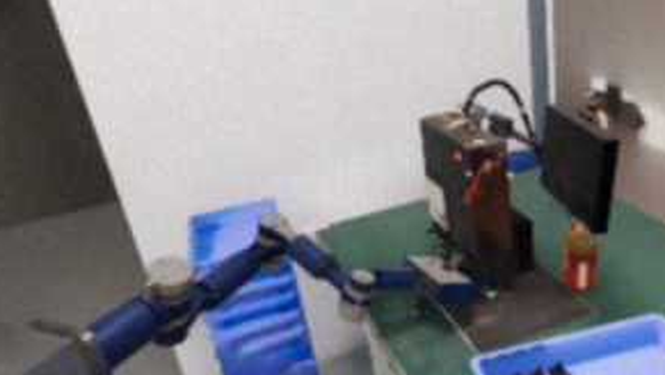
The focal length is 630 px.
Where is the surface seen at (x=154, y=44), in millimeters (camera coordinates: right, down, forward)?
(-520, -422, 2011)

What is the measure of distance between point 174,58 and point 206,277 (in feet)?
3.246

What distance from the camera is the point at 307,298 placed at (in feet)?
7.886

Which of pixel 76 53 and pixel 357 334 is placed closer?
pixel 76 53

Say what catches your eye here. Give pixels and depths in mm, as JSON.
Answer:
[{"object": "black machine", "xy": [497, 229], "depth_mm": 1254}, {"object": "stacked blue tray", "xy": [250, 305], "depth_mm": 1854}]

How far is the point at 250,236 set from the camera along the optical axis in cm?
205.0

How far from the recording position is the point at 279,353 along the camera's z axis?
1924 millimetres

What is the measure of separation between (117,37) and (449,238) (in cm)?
114.3

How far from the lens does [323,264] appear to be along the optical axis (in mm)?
1264

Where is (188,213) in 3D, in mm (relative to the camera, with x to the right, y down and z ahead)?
(-469, 93, 2196)

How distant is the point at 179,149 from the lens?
2124mm

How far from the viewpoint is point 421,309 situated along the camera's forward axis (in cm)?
135.4

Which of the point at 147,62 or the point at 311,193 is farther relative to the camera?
the point at 311,193

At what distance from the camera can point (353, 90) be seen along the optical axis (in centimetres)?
219.5

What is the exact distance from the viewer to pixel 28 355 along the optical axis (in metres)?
0.884

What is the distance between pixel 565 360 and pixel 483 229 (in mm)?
303

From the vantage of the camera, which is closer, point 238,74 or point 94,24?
point 94,24

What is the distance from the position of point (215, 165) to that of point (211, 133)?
4.27 inches
